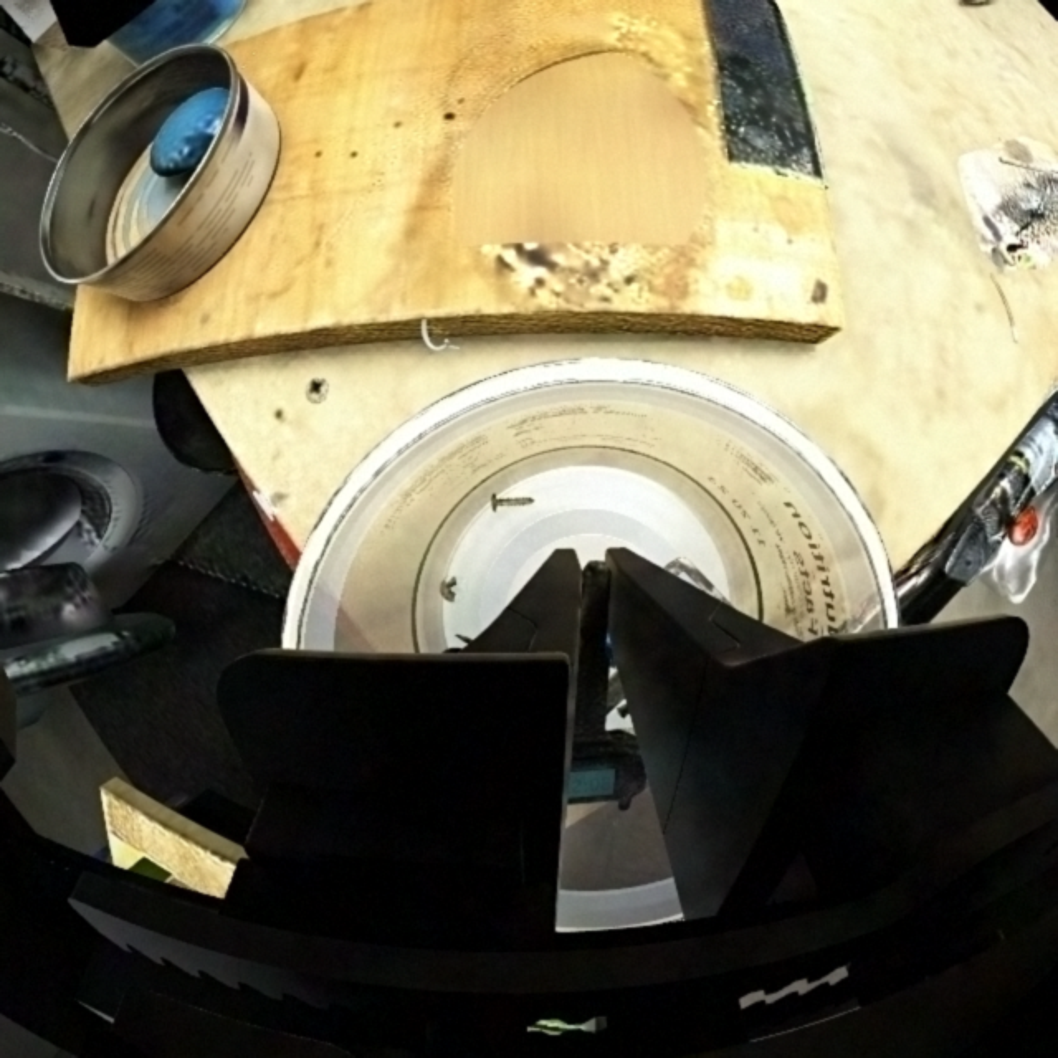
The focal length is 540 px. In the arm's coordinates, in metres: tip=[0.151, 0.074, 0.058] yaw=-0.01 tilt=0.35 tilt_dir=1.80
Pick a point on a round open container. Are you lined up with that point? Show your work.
Round open container: pixel (247, 136)
Where the gripper would land: (580, 552)
Gap right in the image ≈ -0.090 m
Gap up in the image ≈ 0.122 m
Image right, in the arm's axes = (cos(yaw), sin(yaw)) = (cos(-0.01), sin(-0.01)) = (1.000, -0.010)
Image up, in the arm's axes = (-sin(yaw), cos(yaw)) = (0.010, 1.000)
Move = gap right × image right + gap up × image up = -0.090 × (1.000, -0.010) + 0.122 × (0.010, 1.000) = (-0.089, 0.123) m
Target = tip + move = (0.151, 0.074) + (-0.089, 0.123) = (0.062, 0.197) m
Distance to move = √((-0.089)² + 0.123²) = 0.152 m
Lined up (within 0.02 m)? 0.152 ≥ 0.02, so no
